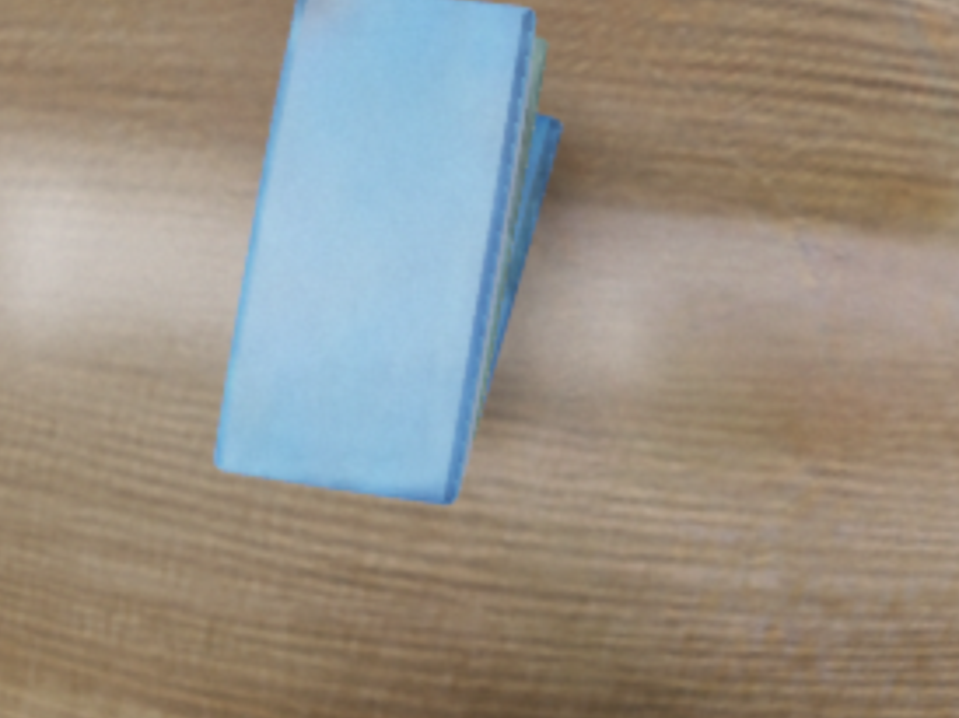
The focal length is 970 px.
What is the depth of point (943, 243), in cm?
19.8
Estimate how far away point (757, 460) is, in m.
0.20
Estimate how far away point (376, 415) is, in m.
0.11
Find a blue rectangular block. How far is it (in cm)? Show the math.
Pixel: (400, 285)
Endpoints: (252, 219), (503, 261)
Span in pixels = sqrt((503 - 252)**2 + (261 - 219)**2) = 254 px
True span ~ 2.9 cm
Depth = focal length * true span / span in pixels = 970 * 2.9 / 254 = 11.1 cm
